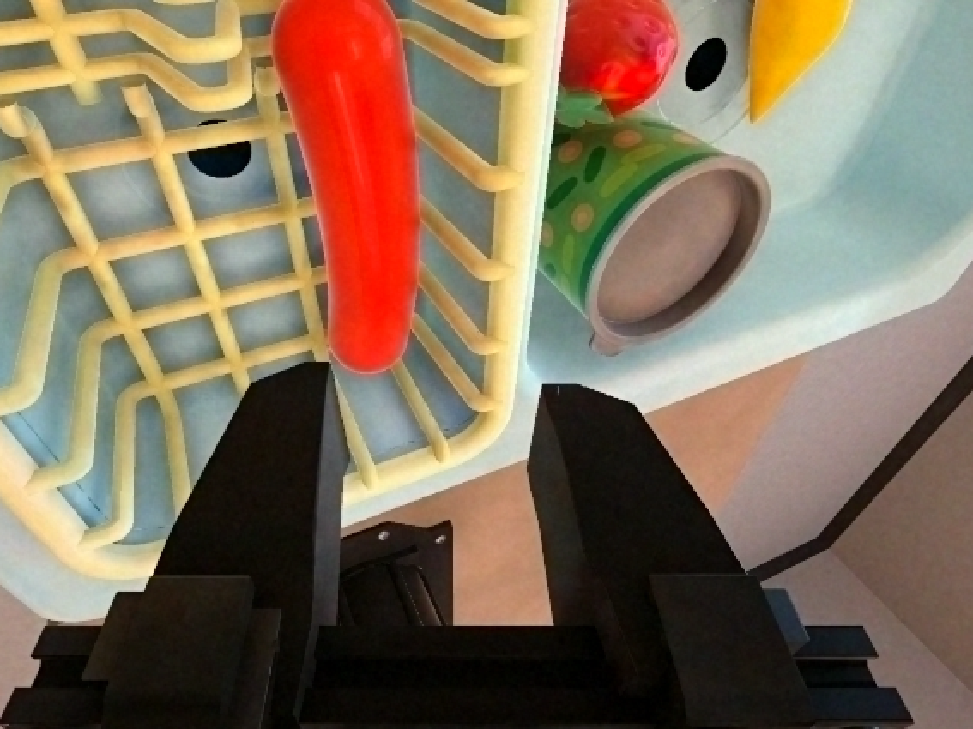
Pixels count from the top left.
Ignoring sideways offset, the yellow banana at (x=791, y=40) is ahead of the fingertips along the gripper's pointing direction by 13.9 cm.
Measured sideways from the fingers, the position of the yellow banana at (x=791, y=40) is 11.4 cm to the right.
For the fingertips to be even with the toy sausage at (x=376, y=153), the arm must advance 5.5 cm.
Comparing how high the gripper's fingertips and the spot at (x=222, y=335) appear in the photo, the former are lower.
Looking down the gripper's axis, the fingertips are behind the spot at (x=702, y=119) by 16.2 cm.
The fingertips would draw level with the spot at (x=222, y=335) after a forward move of 7.2 cm.
